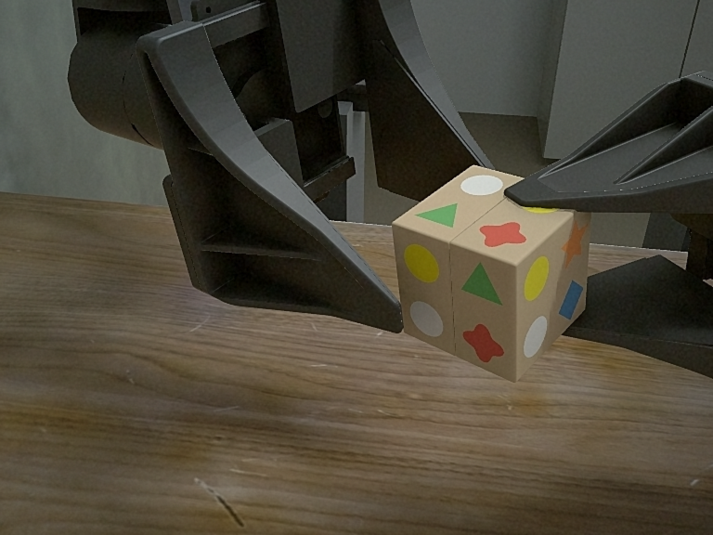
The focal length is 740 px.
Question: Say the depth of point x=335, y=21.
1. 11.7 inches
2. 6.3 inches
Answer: 1.

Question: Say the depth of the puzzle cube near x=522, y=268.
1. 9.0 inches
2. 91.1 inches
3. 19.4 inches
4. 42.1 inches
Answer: 1.

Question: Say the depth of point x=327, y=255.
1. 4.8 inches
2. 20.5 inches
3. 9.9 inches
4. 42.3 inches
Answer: 3.

